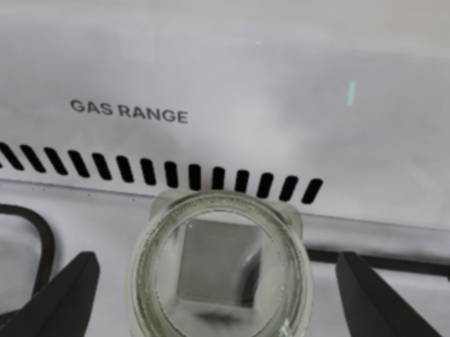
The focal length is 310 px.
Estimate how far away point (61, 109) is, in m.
0.12
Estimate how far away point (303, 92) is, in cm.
10.2
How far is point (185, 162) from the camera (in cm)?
13.7
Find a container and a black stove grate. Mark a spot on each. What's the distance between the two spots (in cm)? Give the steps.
Container: pixel (198, 269), depth ≈ 16.0 cm
Black stove grate: pixel (47, 260), depth ≈ 17.0 cm
Difference across the image ≈ 8.3 cm
Depth difference = 17.0 - 16.0 = 1.0 cm
Straight-line distance = sqrt(difference across the image^2 + depth difference^2) = sqrt(8.3^2 + 1.0^2) = 8.4 cm
